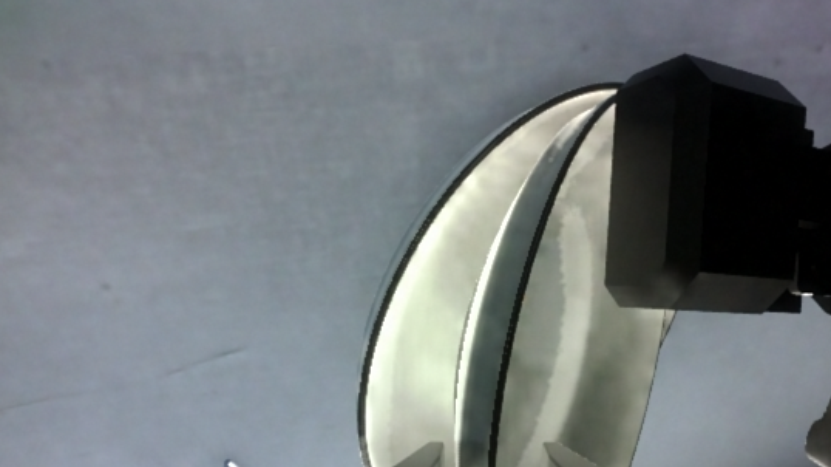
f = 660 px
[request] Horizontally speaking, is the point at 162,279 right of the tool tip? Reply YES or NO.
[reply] NO
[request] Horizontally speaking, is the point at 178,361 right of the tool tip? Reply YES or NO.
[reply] NO
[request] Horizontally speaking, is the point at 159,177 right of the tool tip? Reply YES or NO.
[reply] NO
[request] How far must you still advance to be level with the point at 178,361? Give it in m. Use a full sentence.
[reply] Projected onto the approach axis, the distance from the fingertips to the point at 178,361 comes to 0.107 metres.
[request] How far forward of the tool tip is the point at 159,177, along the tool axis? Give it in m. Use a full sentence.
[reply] In the gripper's forward direction, the gap from the tips to the point at 159,177 measures 0.074 metres.
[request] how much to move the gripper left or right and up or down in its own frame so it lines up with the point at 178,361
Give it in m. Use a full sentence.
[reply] The in-plane displacement from the gripper axis to the point at 178,361 amounts to 0.135 metres to the left and 0.025 metres down.
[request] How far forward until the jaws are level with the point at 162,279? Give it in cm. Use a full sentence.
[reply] The remaining forward travel before the fingers are even with the point at 162,279 is 8.9 centimetres.
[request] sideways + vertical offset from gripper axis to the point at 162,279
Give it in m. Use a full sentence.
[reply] To line the gripper up with the point at 162,279 in its own frame, it should move 0.126 metres to the left and 0.019 metres up.
